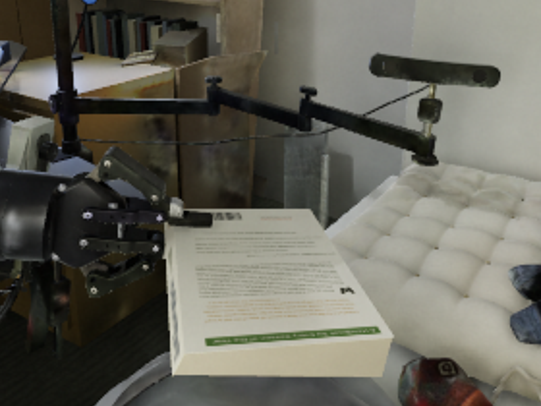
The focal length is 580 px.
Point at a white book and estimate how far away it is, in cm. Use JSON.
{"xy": [242, 273], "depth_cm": 43.7}
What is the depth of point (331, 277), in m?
0.448
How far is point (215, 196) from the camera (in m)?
2.075
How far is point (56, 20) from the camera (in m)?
0.991
